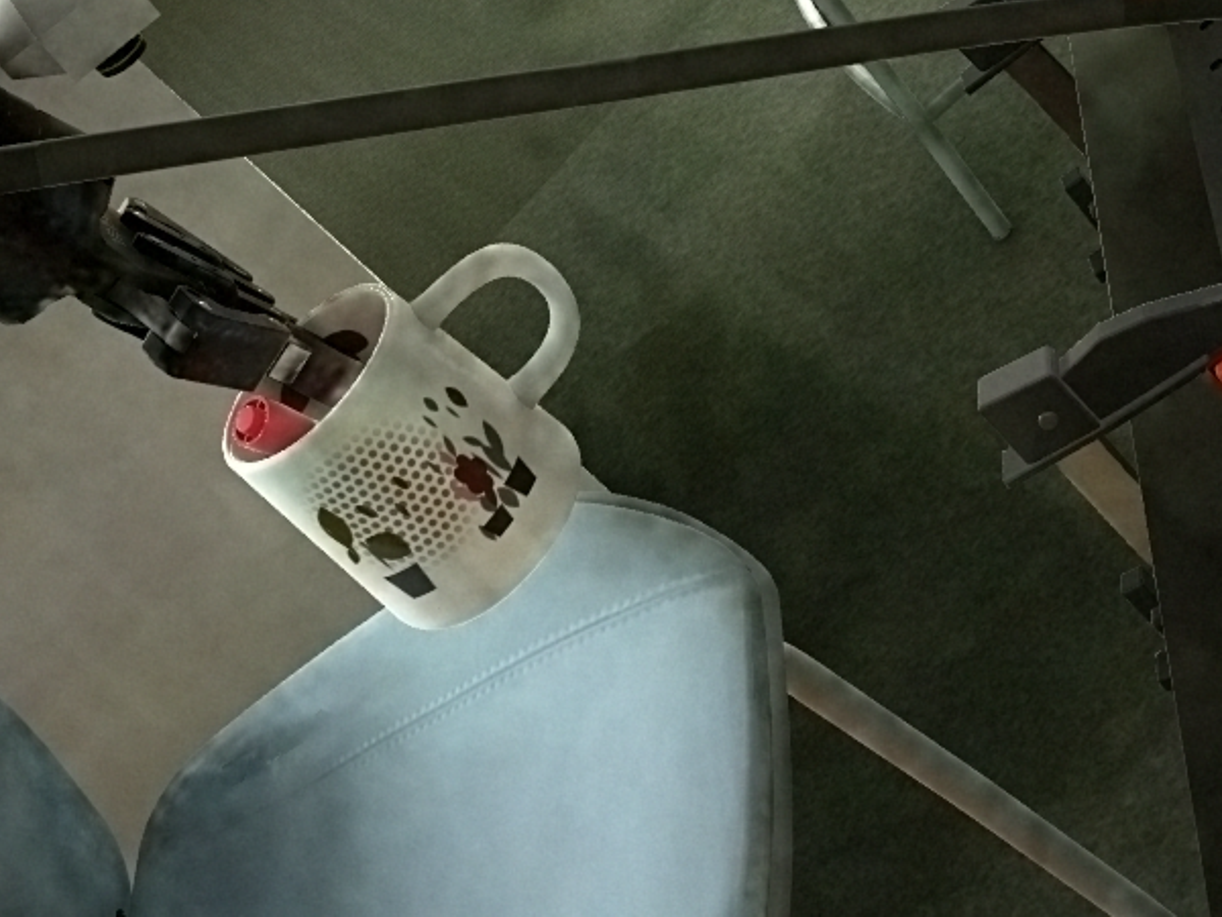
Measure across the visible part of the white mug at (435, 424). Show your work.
Physical size: about 13.4 cm
Edges: (323, 550), (564, 281)
Size in pixels = sqrt((564 - 323)^2 + (550 - 281)^2) = 361 px
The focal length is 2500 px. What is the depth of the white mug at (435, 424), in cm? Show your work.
Distance from the camera = focal length * physical size / size in pixels = 2500 * 13.4 / 361 = 92.8 cm
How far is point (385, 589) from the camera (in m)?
0.940
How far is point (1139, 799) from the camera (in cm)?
171.9
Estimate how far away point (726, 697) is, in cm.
105.5
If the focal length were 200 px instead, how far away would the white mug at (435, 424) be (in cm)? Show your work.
Distance from the camera = focal length * physical size / size in pixels = 200 * 13.4 / 361 = 7.4 cm
